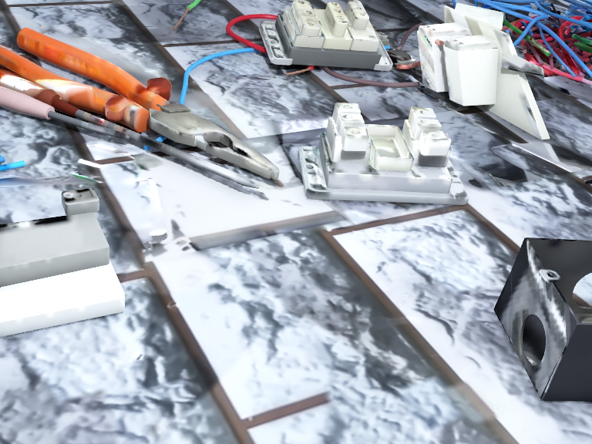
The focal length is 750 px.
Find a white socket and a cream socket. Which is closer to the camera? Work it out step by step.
White socket: pixel (362, 175), depth ~ 40.5 cm
Cream socket: pixel (357, 49), depth ~ 55.2 cm
Compare the depths: 40.5 < 55.2
Answer: white socket
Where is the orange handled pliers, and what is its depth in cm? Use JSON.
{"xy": [181, 124], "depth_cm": 43.3}
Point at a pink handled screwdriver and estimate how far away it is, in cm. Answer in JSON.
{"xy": [22, 105], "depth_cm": 43.6}
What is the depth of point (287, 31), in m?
0.548
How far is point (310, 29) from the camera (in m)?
0.529
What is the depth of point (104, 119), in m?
0.435
